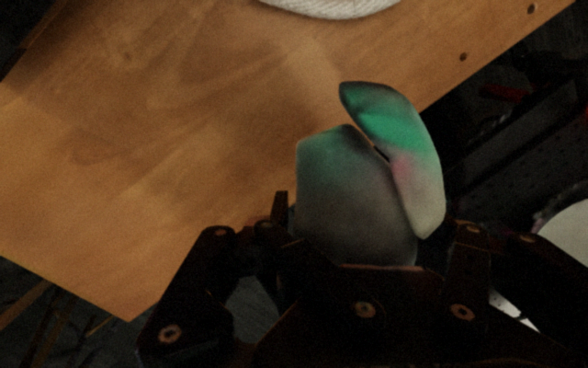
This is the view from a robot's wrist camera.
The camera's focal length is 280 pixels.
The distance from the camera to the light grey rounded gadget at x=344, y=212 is five inches.
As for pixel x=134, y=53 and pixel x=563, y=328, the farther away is pixel x=134, y=53.
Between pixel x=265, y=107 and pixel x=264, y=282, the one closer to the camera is pixel x=264, y=282.
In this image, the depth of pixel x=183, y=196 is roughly thirteen inches.
